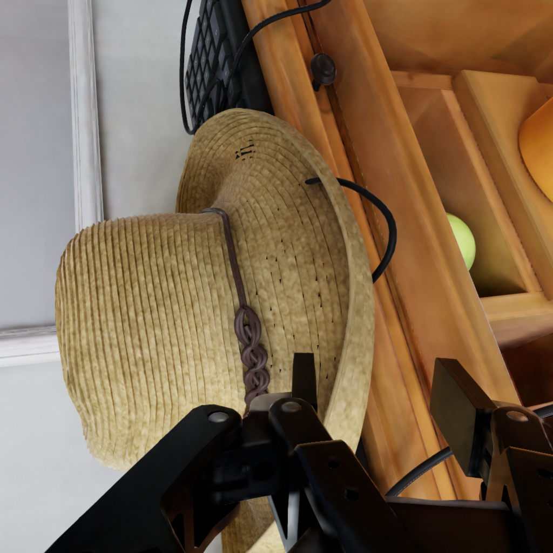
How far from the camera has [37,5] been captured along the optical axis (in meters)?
0.601

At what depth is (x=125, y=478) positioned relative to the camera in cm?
9.2

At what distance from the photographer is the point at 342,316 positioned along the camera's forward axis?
0.228 m

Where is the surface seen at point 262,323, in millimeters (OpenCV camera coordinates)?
(-7, 25, 243)

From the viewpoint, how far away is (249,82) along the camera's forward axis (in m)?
0.325

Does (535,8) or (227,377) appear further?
(535,8)

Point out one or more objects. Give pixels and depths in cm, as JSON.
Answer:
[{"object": "black power cord", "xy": [422, 467], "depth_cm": 19.1}]

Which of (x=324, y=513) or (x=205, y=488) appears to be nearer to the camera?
(x=324, y=513)

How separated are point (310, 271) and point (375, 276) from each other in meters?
0.039

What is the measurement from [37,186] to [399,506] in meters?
0.511

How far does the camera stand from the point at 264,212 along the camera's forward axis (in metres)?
0.261

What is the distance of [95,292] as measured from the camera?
242 mm

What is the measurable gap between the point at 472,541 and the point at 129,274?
7.96 inches

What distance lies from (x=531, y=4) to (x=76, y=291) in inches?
20.92

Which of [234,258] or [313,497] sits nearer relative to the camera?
[313,497]

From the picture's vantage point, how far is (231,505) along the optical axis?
11.7 cm

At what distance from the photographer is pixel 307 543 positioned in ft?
0.267

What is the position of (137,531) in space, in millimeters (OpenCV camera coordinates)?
(-24, 43, 79)
